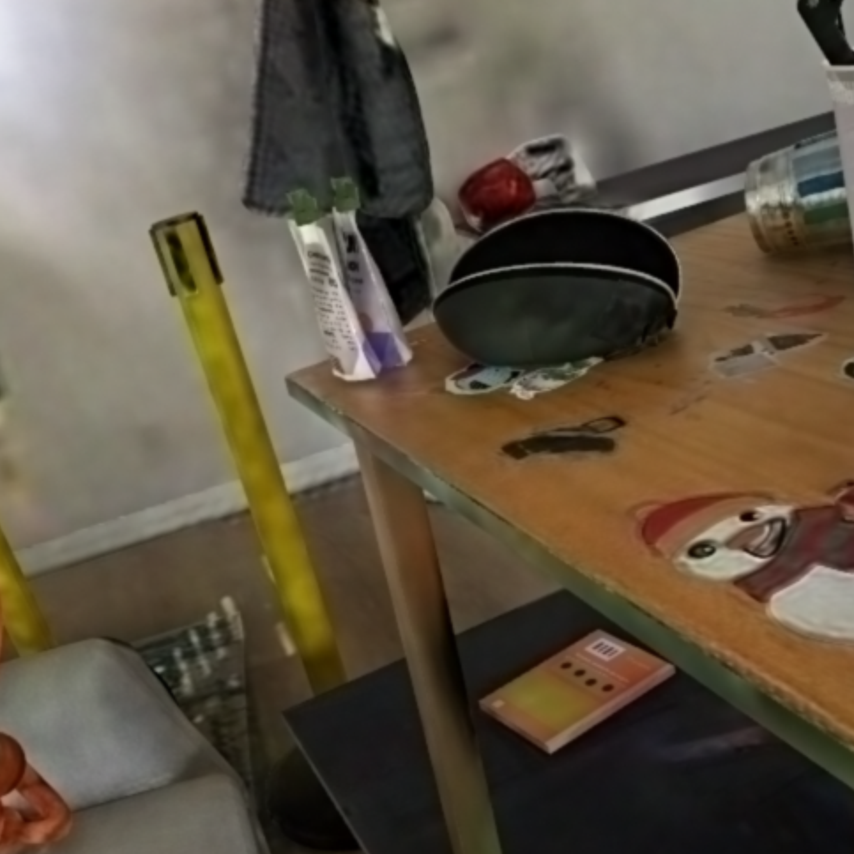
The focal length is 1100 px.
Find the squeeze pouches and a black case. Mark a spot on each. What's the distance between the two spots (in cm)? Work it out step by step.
Squeeze pouches: pixel (352, 244), depth ≈ 75.5 cm
Black case: pixel (594, 273), depth ≈ 66.8 cm
Offset across the image ≈ 15.5 cm
Depth offset = 75.5 − 66.8 = 8.7 cm
Total distance = √(offset across the image² + depth offset²) = √(15.5² + 8.7²) = 17.8 cm
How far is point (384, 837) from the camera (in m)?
1.15
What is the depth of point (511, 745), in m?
1.23
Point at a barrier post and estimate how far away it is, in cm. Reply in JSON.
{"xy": [209, 322], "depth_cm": 154.8}
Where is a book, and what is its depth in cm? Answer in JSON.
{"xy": [559, 711], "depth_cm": 124.9}
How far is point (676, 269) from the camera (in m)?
0.70
